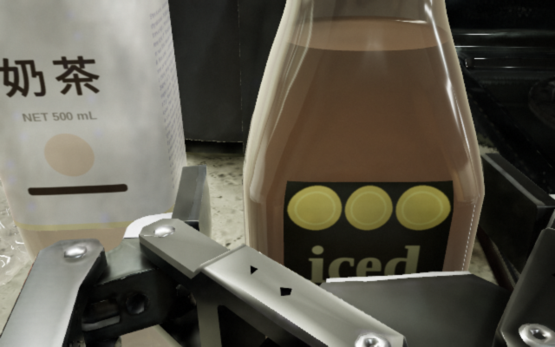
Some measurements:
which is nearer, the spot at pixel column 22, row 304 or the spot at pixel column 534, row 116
spot at pixel column 22, row 304
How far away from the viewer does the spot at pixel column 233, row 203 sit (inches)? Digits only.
13.4
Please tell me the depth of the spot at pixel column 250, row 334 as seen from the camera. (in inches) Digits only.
4.0
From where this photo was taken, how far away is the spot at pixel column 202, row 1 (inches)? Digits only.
13.6
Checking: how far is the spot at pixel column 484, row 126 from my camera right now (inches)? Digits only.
12.3
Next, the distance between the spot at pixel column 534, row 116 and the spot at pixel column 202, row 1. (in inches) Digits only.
9.7
